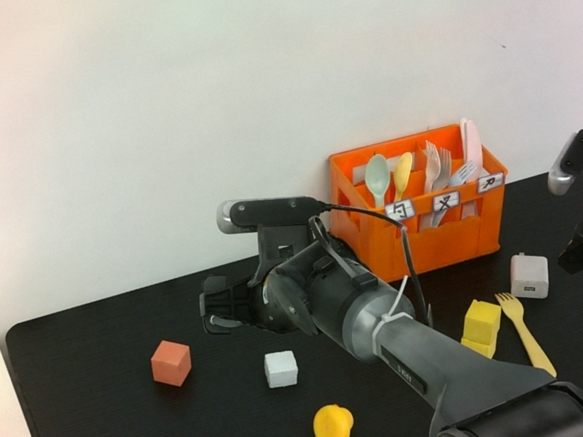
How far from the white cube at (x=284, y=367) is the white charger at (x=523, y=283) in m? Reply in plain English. I'd say 0.33 metres.
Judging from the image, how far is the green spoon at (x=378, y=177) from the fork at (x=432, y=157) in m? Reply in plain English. Around 0.07 metres.
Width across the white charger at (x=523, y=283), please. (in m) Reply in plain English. 0.05 metres wide.
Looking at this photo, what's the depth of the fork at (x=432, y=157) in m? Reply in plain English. Close to 1.53 metres.
